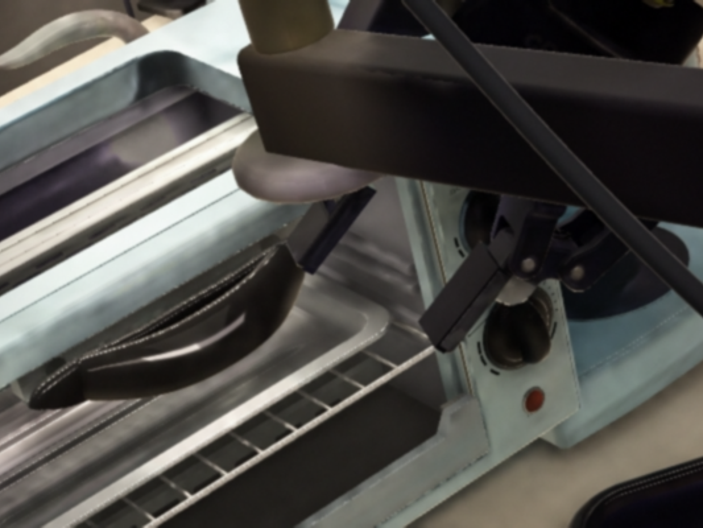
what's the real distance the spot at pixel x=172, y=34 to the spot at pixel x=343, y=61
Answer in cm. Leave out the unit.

44.9

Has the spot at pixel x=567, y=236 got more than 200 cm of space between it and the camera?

No

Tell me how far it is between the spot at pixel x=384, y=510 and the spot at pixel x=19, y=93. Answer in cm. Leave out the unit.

66.0

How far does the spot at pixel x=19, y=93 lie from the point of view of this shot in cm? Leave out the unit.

146.5

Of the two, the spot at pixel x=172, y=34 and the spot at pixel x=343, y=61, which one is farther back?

spot at pixel x=172, y=34

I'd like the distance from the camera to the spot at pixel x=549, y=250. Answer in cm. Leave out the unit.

75.1

